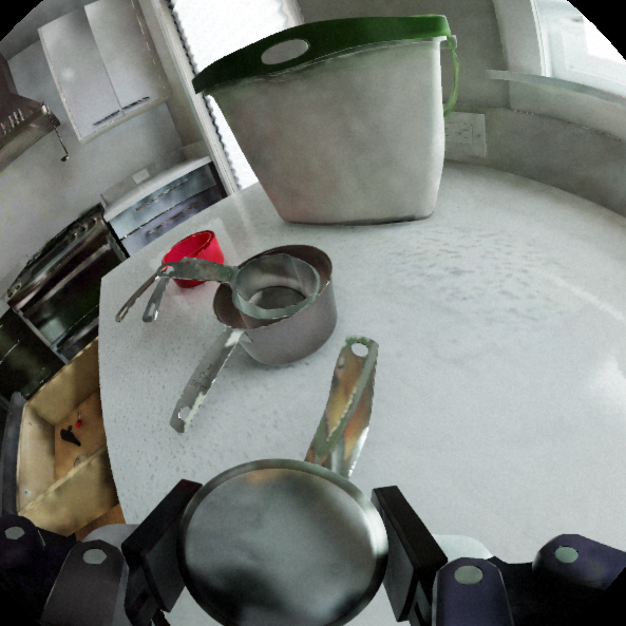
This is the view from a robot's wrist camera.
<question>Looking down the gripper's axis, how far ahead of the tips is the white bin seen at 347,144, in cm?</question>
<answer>about 13.0 centimetres</answer>
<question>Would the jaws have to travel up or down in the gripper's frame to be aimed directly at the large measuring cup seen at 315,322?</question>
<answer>up</answer>
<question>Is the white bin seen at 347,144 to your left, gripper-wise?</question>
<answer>no</answer>
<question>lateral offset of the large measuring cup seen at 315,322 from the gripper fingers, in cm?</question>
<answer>right 1.1 centimetres</answer>
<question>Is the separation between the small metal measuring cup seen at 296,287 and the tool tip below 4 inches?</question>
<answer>no</answer>
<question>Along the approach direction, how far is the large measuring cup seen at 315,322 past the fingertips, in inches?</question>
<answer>about 3.8 inches</answer>
